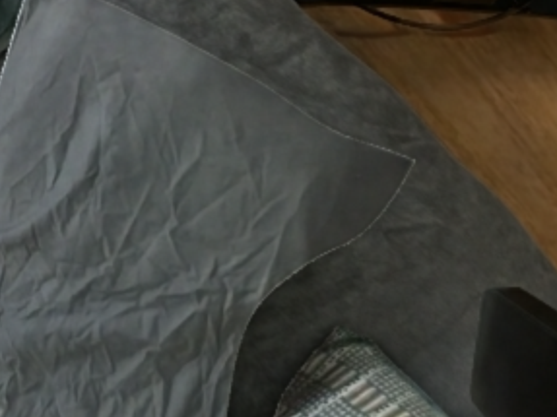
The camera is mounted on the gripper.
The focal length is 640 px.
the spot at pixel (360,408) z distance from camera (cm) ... 53.6
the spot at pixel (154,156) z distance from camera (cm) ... 50.7
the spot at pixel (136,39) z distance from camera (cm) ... 50.6
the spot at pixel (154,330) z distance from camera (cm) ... 52.0
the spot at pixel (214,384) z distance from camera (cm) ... 52.5
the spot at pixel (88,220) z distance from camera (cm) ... 51.0
